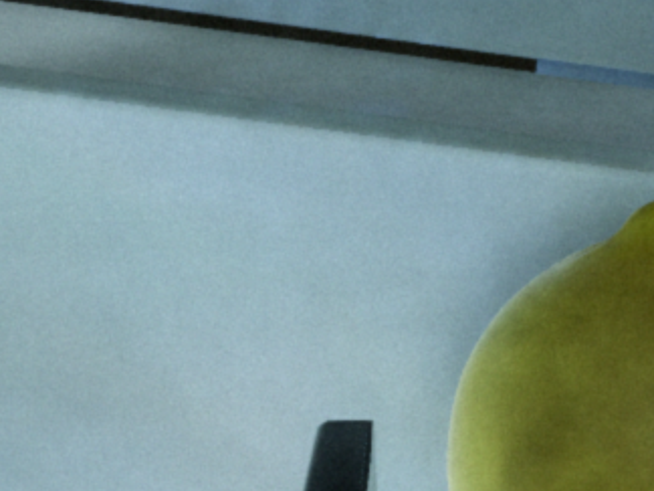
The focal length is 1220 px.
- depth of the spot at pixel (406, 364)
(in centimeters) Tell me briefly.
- 20.6 centimetres.
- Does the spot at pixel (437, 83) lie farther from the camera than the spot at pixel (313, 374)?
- yes
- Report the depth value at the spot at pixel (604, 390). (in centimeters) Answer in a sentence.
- The spot at pixel (604, 390) sits about 14.7 centimetres away.
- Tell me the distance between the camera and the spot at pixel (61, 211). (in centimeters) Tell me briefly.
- 20.4 centimetres, roughly.
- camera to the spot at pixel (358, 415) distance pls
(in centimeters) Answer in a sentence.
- It's about 21.0 centimetres away.
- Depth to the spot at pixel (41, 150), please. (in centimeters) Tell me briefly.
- Roughly 20.2 centimetres from the viewpoint.
